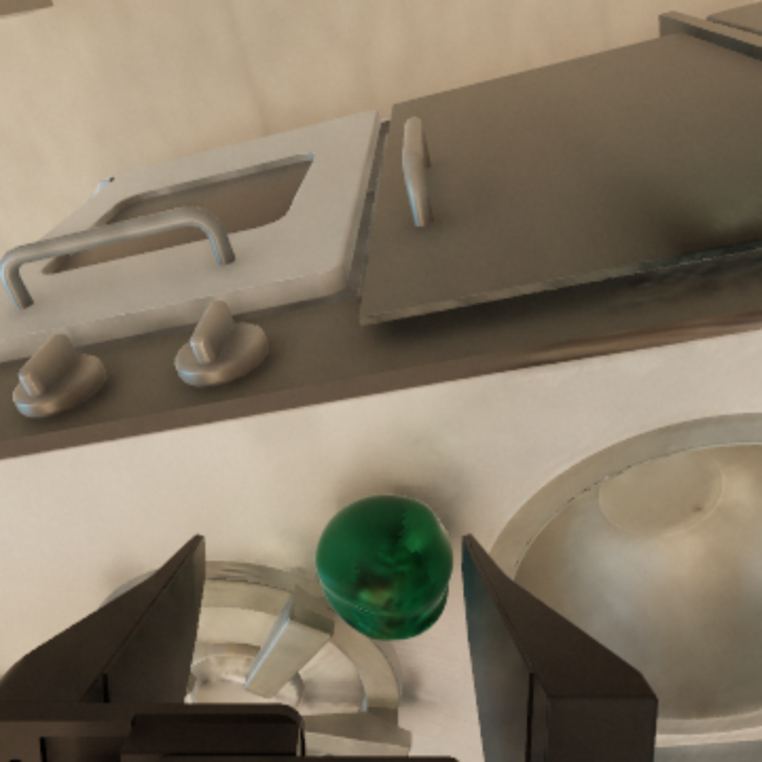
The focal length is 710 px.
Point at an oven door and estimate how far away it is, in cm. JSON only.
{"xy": [149, 255], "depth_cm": 39.0}
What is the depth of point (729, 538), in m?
0.308
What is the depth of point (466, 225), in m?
0.308
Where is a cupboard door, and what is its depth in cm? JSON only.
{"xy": [657, 161], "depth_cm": 31.6}
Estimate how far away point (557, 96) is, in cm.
46.7
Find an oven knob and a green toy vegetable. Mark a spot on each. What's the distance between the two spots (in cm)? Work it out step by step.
Oven knob: at (58, 369), depth ≈ 28.5 cm
Green toy vegetable: at (367, 583), depth ≈ 20.8 cm
Difference across the image ≈ 13.9 cm
Depth difference = 28.5 − 20.8 = 7.7 cm
Total distance = √(difference across the image² + depth difference²) = √(13.9² + 7.7²) = 15.9 cm
